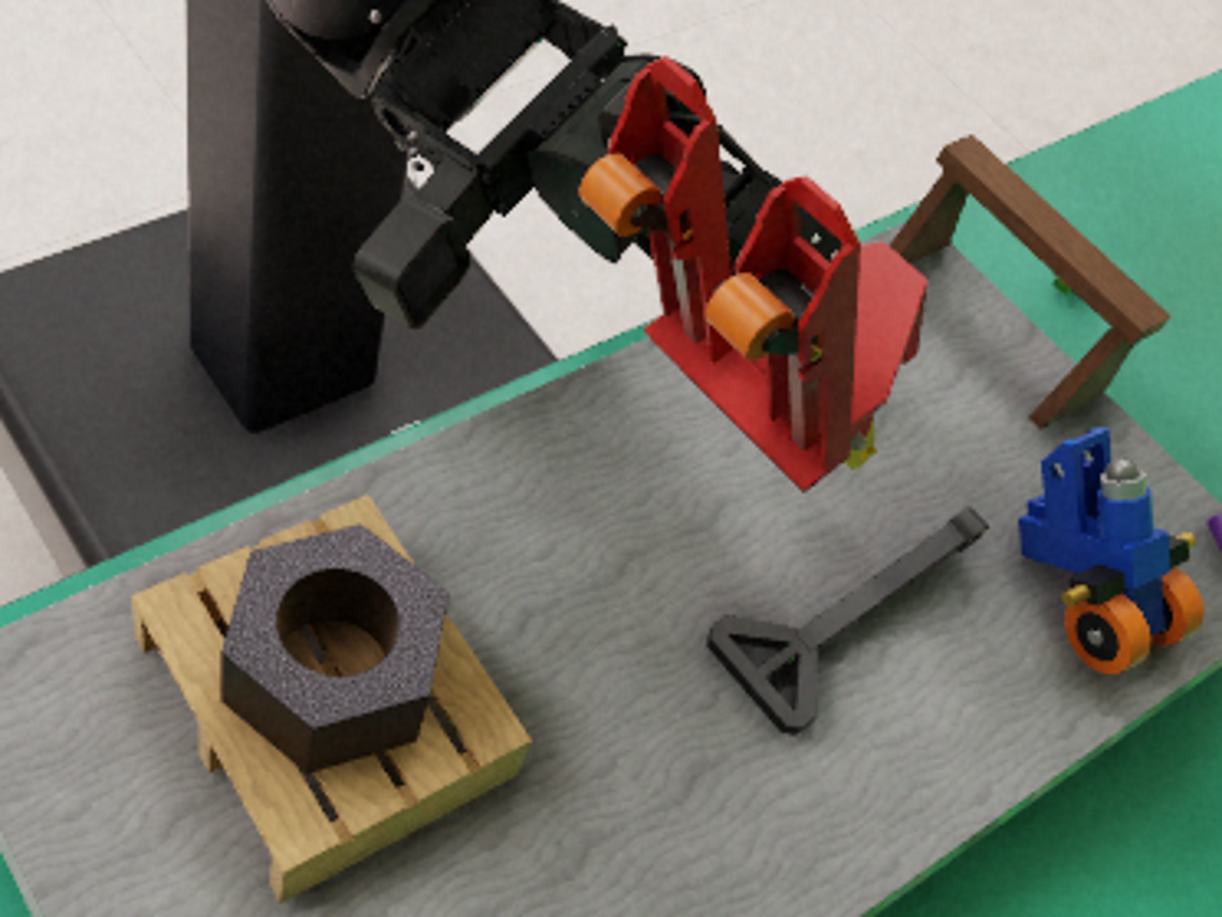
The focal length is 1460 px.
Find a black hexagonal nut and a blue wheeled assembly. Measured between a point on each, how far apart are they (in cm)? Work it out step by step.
Black hexagonal nut: pixel (372, 593), depth ≈ 61.5 cm
Blue wheeled assembly: pixel (1105, 527), depth ≈ 71.0 cm
Difference across the image ≈ 35.3 cm
Depth difference = 71.0 − 61.5 = 9.5 cm
Total distance = √(difference across the image² + depth difference²) = √(35.3² + 9.5²) = 36.6 cm
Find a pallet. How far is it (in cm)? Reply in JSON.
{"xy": [494, 737], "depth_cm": 62.3}
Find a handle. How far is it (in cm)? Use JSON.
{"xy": [822, 629], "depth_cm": 70.4}
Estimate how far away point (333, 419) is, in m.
1.54
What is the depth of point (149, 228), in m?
1.66
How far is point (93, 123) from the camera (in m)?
2.12
